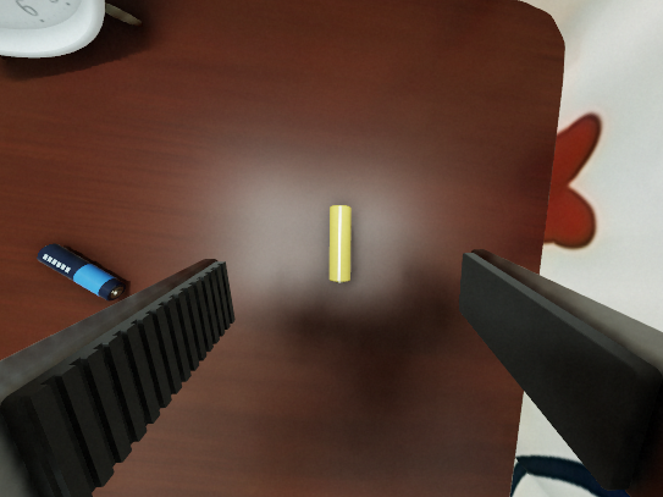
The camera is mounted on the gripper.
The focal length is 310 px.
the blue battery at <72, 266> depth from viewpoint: 20.6 cm
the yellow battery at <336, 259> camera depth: 19.6 cm
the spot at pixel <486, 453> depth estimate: 19.8 cm
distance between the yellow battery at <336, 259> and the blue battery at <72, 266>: 16.2 cm
